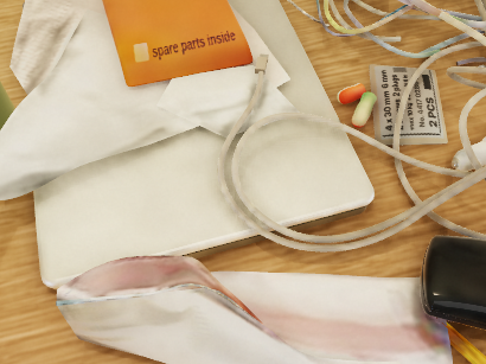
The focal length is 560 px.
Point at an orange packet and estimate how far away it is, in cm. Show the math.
Pixel: (164, 33)
Opposite edges: (109, 26), (228, 2)
Size in pixels = sqrt((228 - 109)^2 + (26 - 2)^2) = 121 px
Real size: about 9.5 cm
Distance from the camera = focal length * real size / size in pixels = 560 * 9.5 / 121 = 44.0 cm
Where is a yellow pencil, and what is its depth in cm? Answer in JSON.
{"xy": [484, 362], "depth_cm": 30.7}
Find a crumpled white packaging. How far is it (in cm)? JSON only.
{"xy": [395, 353], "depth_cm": 31.4}
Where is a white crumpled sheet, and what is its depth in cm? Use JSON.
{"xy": [61, 116], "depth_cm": 37.9}
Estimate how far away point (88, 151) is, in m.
0.364
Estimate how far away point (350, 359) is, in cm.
31.6
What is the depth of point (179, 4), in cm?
44.1
